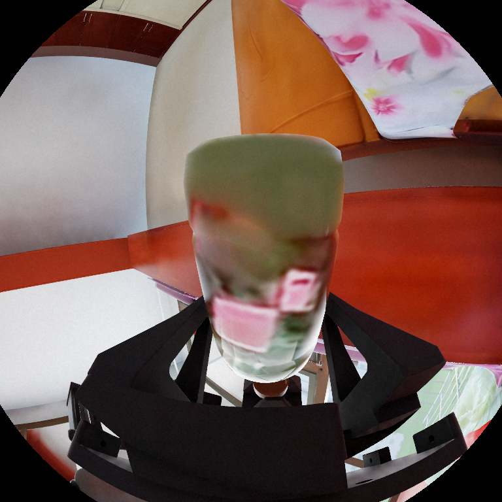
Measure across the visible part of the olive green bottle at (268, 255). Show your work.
Real size ≈ 5.3 cm
Edge pixels: (196, 266), (337, 246)
Apparent size = √((337 - 196)² + (266 - 246)²) = 142 px
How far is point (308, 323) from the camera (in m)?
0.08
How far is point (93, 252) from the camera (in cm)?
133.9
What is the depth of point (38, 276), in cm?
96.6
